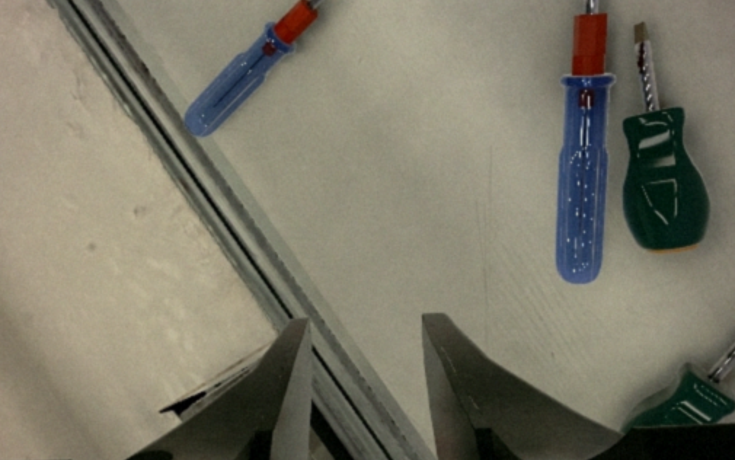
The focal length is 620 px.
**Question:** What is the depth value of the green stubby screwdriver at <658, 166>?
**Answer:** approx. 10.2in

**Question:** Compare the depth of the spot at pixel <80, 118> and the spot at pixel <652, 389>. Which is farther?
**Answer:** the spot at pixel <80, 118>

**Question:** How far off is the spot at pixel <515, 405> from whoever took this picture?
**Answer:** approx. 3.6in

